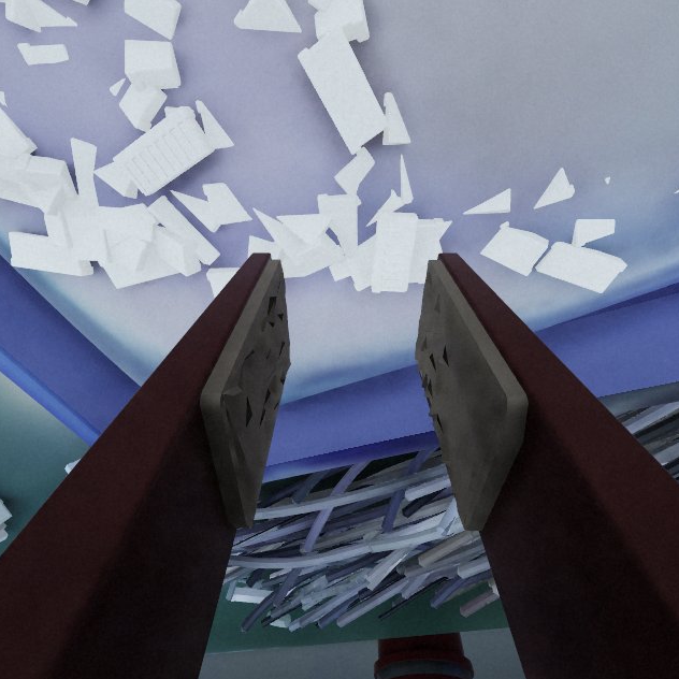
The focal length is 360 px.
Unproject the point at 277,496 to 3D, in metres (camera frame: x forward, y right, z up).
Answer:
(0.193, -0.033, -0.085)

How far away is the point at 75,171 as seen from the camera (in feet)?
0.286

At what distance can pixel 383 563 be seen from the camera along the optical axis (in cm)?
17.5

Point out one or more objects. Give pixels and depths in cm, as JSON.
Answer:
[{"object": "white connector housing", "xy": [398, 233], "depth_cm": 8.8}]

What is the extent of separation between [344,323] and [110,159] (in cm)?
7.6

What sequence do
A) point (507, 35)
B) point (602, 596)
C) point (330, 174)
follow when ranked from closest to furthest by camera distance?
1. point (602, 596)
2. point (507, 35)
3. point (330, 174)

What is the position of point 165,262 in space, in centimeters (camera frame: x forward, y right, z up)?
(10.3, -4.9, 2.2)

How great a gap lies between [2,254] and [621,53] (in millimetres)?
165

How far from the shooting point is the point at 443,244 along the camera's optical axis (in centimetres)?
9.7

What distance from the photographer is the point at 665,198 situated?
0.288 ft

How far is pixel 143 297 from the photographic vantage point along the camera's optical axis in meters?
0.113

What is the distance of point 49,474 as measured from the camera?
8.49 inches

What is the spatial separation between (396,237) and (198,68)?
55 millimetres

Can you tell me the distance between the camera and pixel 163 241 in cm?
9.6

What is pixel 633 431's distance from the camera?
13.9cm

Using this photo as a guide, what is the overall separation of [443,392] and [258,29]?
7.8 centimetres

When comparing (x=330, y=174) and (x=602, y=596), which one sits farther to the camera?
(x=330, y=174)
